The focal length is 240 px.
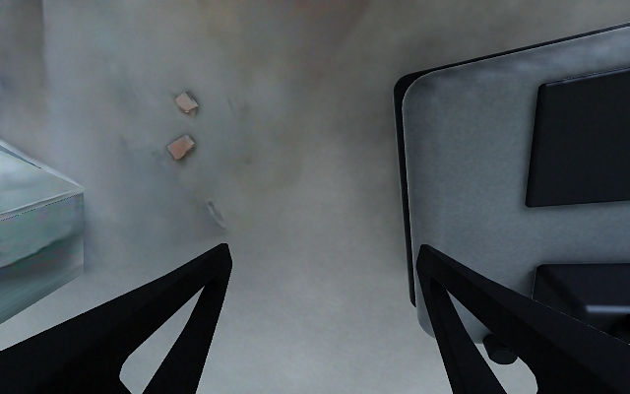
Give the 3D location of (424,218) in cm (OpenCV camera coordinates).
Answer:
(16.5, 3.2, 36.0)

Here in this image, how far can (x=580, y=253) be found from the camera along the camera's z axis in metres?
0.322

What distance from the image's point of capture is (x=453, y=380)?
85mm

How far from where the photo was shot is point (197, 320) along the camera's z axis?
0.094 metres

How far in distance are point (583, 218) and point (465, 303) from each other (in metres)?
0.372

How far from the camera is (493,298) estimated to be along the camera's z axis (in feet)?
0.211

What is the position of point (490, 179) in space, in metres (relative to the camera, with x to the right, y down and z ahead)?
(0.229, -0.022, 0.312)

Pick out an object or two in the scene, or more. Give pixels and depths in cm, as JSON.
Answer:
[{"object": "small wood offcut", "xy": [186, 98], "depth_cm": 56.4}]

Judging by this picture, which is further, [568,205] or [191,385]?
[568,205]

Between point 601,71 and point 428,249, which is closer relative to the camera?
point 428,249

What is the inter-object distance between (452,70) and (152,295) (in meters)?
0.363

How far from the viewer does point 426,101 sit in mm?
297

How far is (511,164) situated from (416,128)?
0.402 ft

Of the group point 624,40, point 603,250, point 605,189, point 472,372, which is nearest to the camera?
point 472,372

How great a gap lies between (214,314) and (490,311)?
98 millimetres

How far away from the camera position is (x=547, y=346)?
0.050m

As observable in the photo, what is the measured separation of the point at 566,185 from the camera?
28.9cm

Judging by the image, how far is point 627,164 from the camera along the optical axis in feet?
0.876
